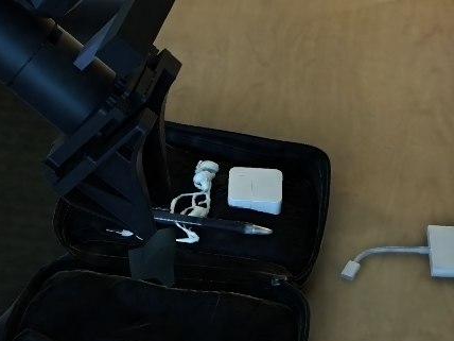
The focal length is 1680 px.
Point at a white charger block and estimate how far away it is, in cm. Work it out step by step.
Location: (265, 193)
Edges: (228, 188), (281, 192)
Size in the image = √((281 - 228)² + (192 - 188)²) = 53 px
Real size ≈ 4.4 cm
Distance from the camera = focal length × real size / size in the image = 1680 × 4.4 / 53 = 139.5 cm
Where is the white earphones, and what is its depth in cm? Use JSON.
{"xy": [205, 173], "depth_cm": 141.8}
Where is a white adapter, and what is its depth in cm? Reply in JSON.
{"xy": [441, 255], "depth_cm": 136.7}
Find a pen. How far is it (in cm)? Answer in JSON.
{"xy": [233, 224], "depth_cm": 136.8}
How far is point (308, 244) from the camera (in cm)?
137.3
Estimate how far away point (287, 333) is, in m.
1.293
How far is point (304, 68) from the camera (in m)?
1.572
